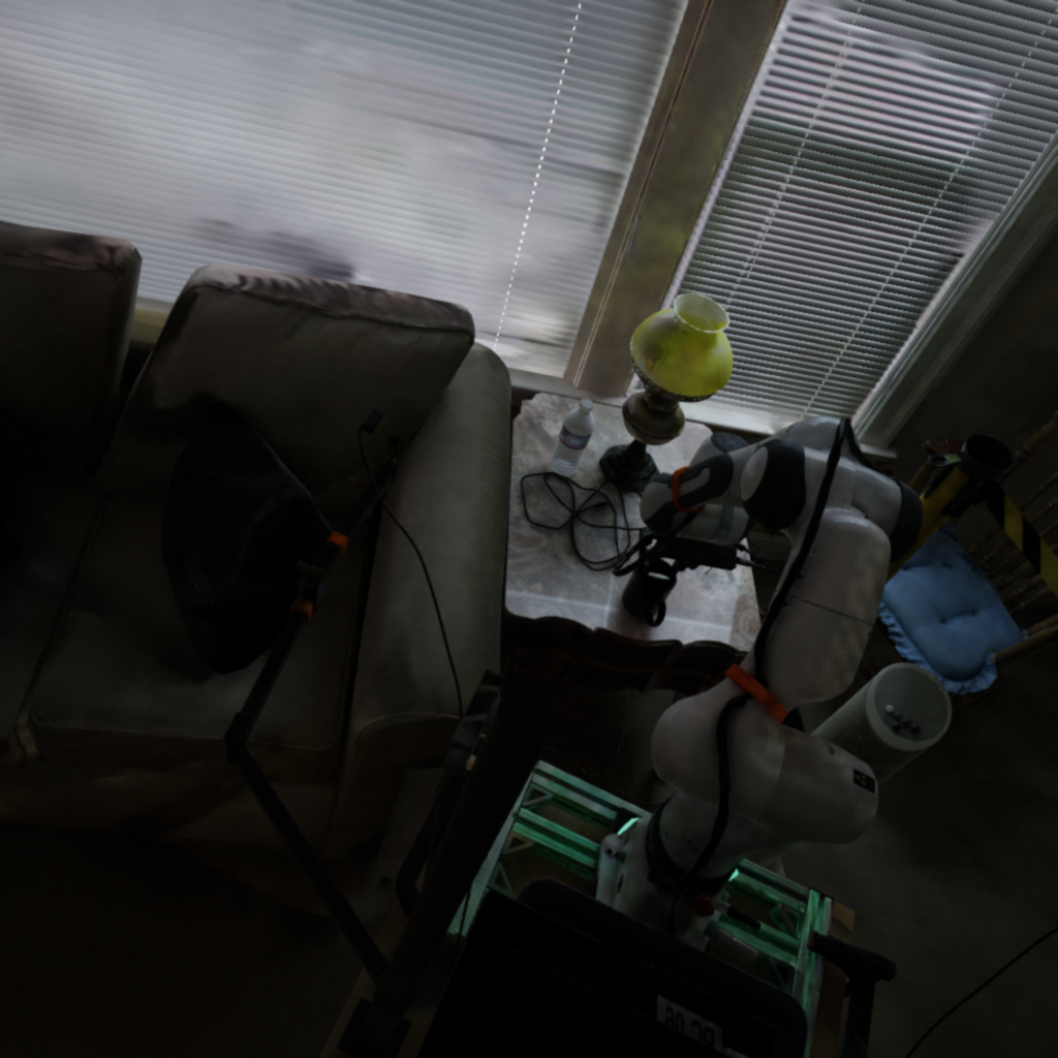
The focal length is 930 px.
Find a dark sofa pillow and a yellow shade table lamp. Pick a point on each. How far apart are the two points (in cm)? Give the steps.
Dark sofa pillow: at (217, 516), depth ≈ 156.4 cm
Yellow shade table lamp: at (691, 365), depth ≈ 173.3 cm
Offset in the image plane ≈ 87.6 cm
Depth offset = 173.3 - 156.4 = 16.9 cm
Total distance = √(offset in the image plane² + depth offset²) = √(87.6² + 16.9²) = 89.2 cm
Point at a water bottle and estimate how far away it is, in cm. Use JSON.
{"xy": [577, 433], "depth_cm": 191.1}
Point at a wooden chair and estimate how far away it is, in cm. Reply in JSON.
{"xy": [1037, 635], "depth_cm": 200.8}
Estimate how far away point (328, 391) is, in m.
1.693
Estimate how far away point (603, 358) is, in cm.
220.6
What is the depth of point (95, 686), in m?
1.550
